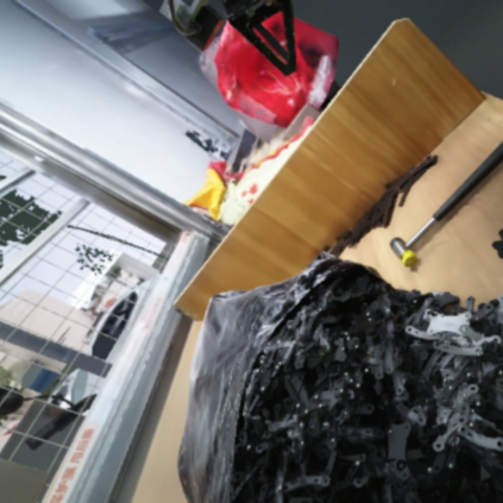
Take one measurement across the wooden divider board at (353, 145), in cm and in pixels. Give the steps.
True span: about 78.2 cm
Edges: (187, 312), (444, 55)
Apparent span = sqrt((444 - 187)^2 + (312 - 55)^2) = 363 px
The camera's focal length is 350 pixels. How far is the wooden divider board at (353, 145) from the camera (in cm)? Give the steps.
Distance = focal length * true span / apparent span = 350 * 78.2 / 363 = 75.4 cm
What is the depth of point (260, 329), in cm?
42.7
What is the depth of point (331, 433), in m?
0.332
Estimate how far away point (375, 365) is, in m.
0.357
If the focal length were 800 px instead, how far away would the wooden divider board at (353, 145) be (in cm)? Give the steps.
Distance = focal length * true span / apparent span = 800 * 78.2 / 363 = 172.3 cm
